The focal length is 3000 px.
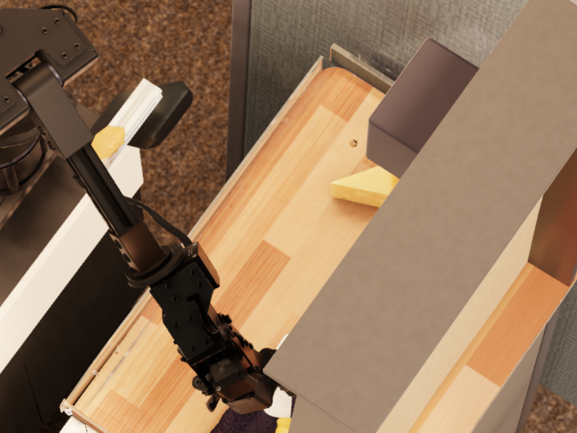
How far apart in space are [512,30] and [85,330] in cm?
93.9

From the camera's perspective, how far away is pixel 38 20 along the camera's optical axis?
2.255m

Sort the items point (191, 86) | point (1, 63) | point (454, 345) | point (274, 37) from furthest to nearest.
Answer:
point (191, 86)
point (274, 37)
point (454, 345)
point (1, 63)

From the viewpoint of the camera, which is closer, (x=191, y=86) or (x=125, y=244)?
(x=125, y=244)

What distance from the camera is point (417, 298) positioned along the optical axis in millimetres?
2036

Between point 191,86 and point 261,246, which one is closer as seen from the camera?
point 261,246

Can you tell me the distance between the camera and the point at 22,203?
104.85 inches

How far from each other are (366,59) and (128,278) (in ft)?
1.513

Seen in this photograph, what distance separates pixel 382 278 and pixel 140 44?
4.059 ft

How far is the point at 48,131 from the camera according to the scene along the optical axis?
2.260m

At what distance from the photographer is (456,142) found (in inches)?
81.61

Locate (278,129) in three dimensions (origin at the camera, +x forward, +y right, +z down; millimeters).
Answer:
(2640, -9, -76)

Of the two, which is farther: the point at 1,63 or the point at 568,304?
the point at 568,304

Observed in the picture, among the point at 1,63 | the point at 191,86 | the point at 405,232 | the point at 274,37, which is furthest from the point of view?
the point at 191,86

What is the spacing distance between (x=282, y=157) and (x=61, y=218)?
0.205m

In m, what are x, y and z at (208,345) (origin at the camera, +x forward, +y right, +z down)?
(2.339, -0.062, 0.100)

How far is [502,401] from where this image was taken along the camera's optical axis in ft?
9.034

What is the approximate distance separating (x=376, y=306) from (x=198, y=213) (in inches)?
45.33

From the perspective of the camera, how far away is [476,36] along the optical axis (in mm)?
2527

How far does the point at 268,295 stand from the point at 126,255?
298 millimetres

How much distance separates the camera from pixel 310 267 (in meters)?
2.599

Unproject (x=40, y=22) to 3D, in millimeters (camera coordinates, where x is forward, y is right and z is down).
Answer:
(2255, -186, -146)

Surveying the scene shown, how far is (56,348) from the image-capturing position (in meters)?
2.875
